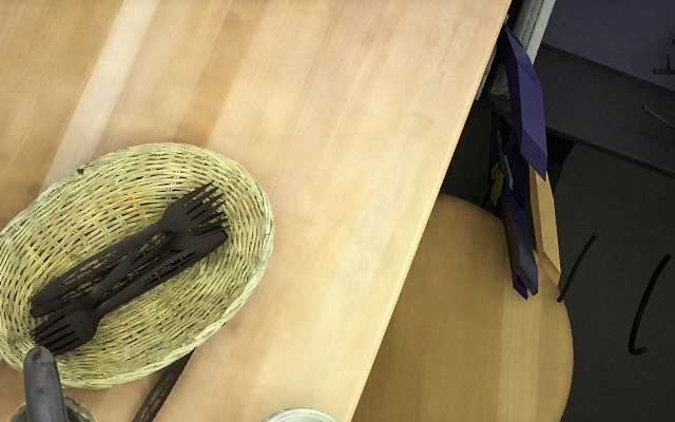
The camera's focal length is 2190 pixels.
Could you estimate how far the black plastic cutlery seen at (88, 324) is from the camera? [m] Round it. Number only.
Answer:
1.6
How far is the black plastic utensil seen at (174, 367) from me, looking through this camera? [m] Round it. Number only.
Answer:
1.7
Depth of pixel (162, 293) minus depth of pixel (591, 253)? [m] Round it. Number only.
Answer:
-1.1
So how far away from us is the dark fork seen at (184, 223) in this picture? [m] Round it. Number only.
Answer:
1.7
